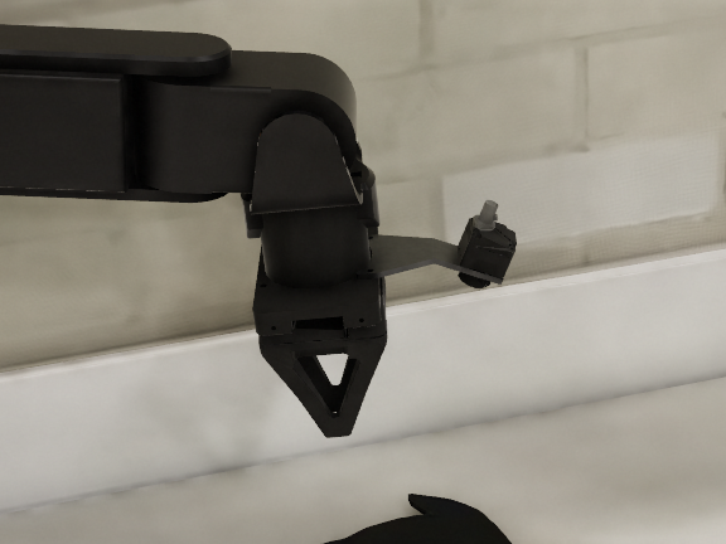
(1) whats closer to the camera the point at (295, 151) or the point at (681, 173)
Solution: the point at (295, 151)
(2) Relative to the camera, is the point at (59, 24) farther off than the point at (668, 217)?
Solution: no
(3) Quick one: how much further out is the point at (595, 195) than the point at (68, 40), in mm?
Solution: 283 mm
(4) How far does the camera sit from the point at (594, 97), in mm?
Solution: 991 mm
